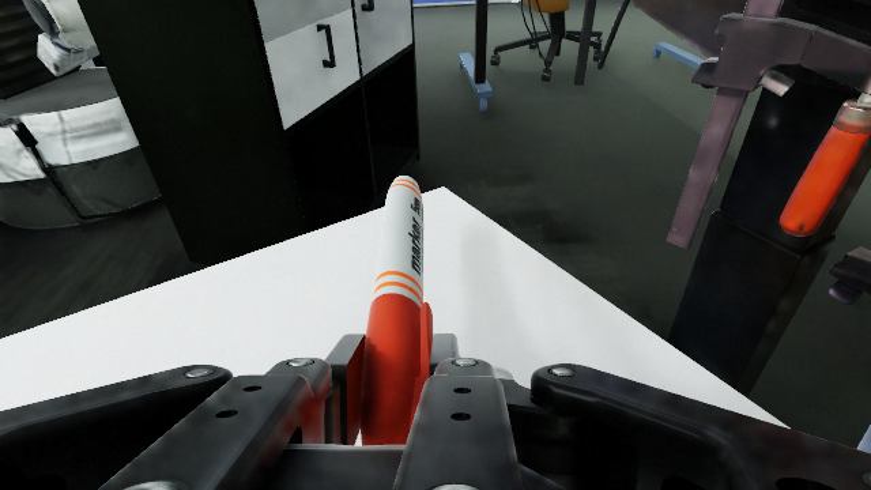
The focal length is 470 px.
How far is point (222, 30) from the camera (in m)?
0.818
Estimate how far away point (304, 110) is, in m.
0.977
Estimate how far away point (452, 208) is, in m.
0.274
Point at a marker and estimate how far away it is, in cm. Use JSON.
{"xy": [398, 257], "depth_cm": 16.3}
